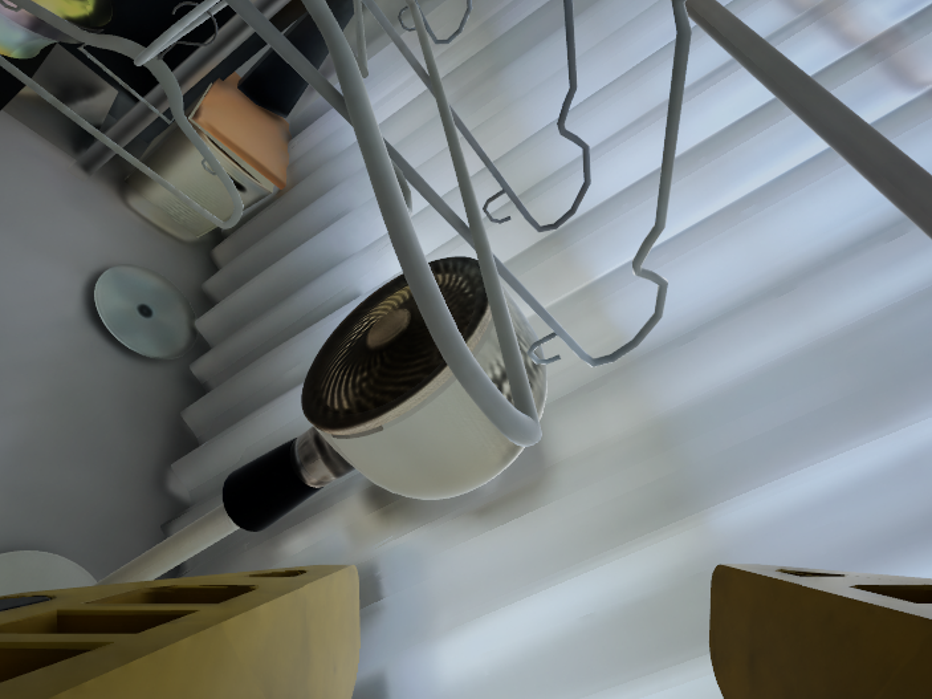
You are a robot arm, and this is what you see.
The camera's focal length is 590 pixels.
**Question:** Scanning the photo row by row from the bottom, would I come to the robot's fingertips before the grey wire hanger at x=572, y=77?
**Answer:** Yes.

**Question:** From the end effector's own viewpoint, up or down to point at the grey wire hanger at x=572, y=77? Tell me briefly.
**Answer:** Go up to aim at the grey wire hanger at x=572, y=77.

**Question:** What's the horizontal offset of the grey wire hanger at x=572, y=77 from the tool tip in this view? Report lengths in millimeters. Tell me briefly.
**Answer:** About 53 mm to the right.

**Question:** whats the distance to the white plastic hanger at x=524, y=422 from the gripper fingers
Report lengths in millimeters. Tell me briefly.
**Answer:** About 105 mm straight-line.

